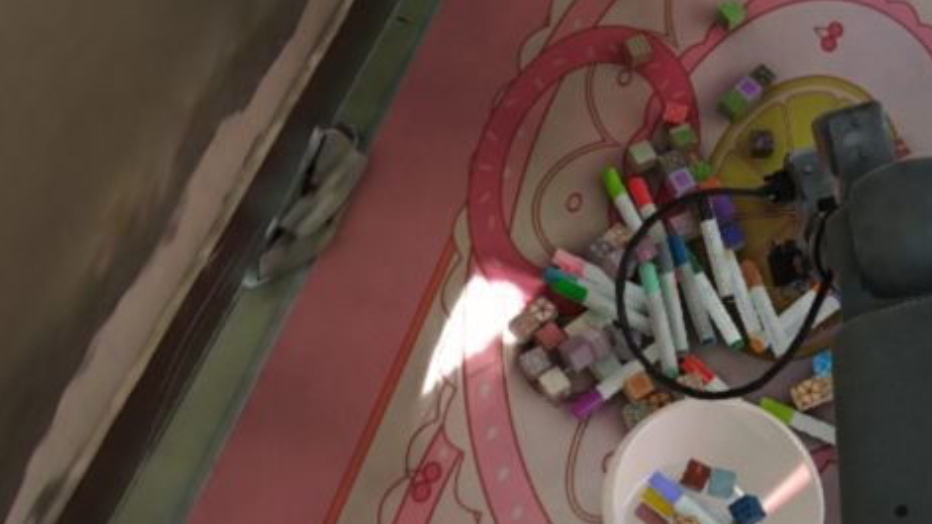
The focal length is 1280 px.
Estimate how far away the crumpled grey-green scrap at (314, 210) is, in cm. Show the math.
True span ≈ 13.8 cm
Edges: (284, 270), (355, 133)
Apparent span = √((355 − 284)² + (270 − 133)²) = 154 px
Depth = focal length × true span ÷ apparent span = 1280 × 13.8 ÷ 154 = 114.7 cm
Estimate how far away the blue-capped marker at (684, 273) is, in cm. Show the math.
True span ≈ 10.5 cm
Edges: (671, 233), (709, 345)
Apparent span = √((709 − 671)² + (345 − 233)²) = 118 px
Depth = focal length × true span ÷ apparent span = 1280 × 10.5 ÷ 118 = 113.9 cm
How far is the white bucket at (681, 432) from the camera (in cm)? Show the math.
True span ≈ 16.6 cm
Edges: (601, 509), (822, 509)
Apparent span = 822 − 601 = 221 px
Depth = focal length × true span ÷ apparent span = 1280 × 16.6 ÷ 221 = 96.1 cm
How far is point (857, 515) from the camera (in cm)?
57.5
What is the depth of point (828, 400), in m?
1.121
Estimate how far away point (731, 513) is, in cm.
105.8
